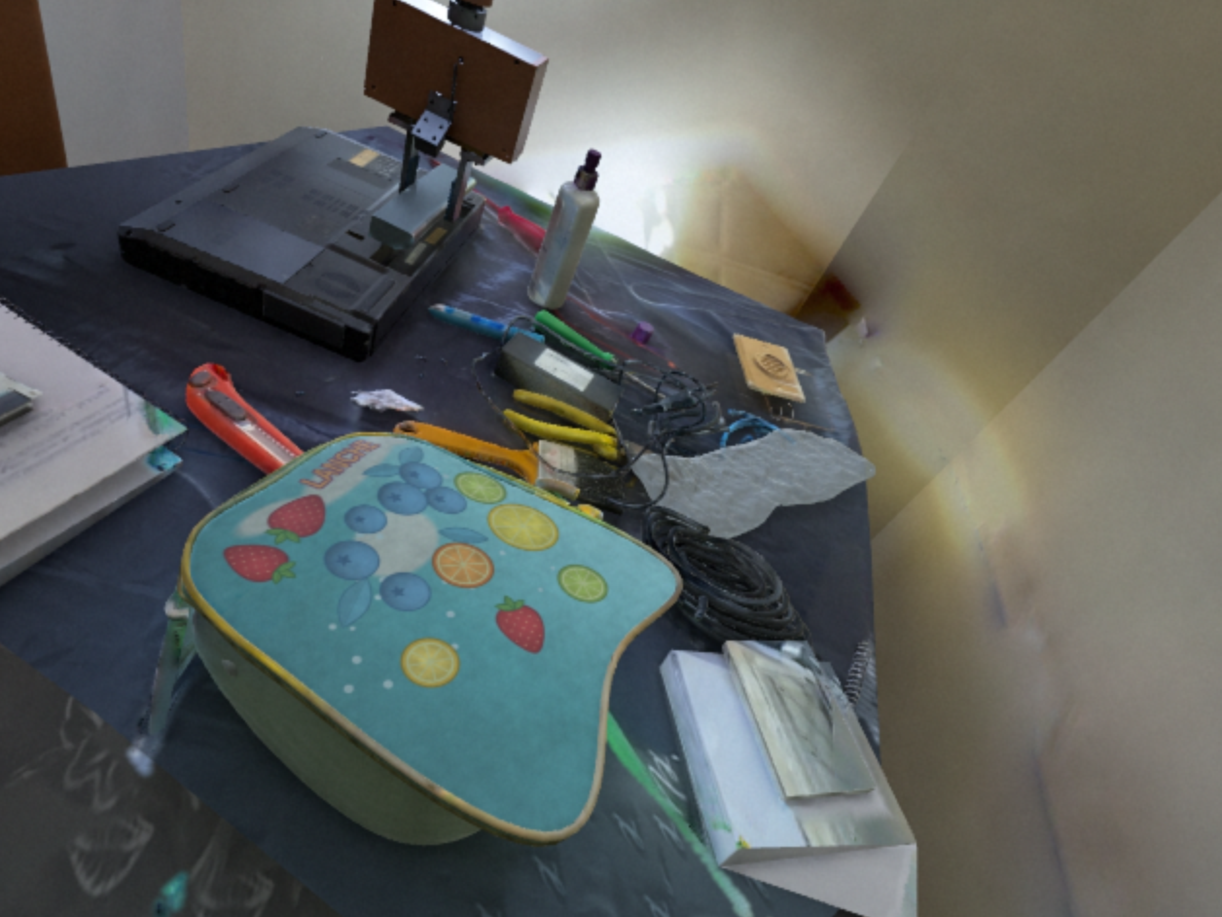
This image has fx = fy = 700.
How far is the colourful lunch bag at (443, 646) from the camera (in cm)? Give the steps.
Physical size ≈ 21.7 cm
Edges: (185, 543), (606, 712)
Size in the image = √((606 - 185)² + (712 - 543)²) = 454 px
Distance from the camera = focal length × physical size / size in the image = 700 × 21.7 / 454 = 33.5 cm
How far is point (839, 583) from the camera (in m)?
0.693
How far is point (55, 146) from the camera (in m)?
0.834
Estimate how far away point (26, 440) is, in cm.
46.3
